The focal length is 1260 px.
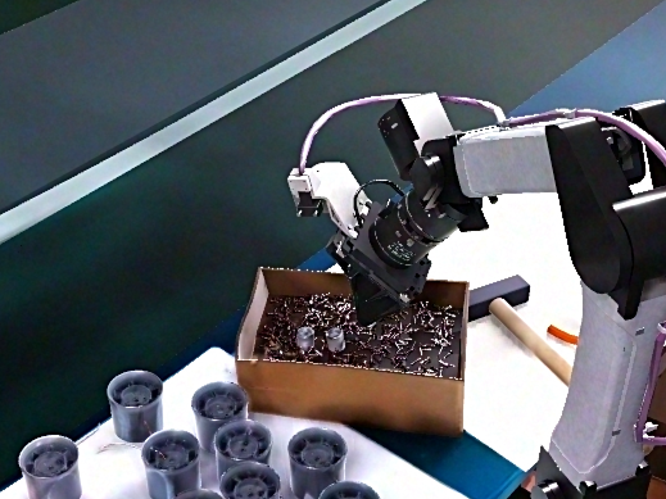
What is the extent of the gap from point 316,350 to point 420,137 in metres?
0.284

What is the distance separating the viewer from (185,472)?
1.198 m

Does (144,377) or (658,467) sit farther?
(658,467)

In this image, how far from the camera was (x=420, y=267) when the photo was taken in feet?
4.151

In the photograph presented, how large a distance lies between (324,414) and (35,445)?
29.4 centimetres

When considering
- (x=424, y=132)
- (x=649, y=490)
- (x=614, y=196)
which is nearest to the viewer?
(x=614, y=196)

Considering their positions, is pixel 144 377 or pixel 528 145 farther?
pixel 144 377

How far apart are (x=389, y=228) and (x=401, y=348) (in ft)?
0.591

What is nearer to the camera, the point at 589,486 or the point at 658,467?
the point at 589,486

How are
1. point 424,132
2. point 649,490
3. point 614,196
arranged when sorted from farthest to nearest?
point 649,490
point 424,132
point 614,196

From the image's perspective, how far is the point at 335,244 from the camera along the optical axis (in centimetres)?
122.6

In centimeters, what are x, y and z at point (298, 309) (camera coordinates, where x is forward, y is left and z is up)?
(140.4, 3.9, -6.7)

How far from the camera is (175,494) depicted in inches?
47.63

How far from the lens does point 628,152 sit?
3.061 feet

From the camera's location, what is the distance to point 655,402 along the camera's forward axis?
6.709ft

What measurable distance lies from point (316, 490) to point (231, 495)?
0.083m

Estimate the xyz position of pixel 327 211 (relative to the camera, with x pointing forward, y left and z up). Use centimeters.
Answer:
(123.2, 0.5, 3.8)

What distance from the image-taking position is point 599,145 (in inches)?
35.17

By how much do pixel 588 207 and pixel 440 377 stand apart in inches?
16.28

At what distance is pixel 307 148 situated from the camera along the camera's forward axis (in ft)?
3.954

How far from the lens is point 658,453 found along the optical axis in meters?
1.753

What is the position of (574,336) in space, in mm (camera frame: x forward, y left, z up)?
(1418, -267, -96)

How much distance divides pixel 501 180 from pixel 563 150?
0.144 m
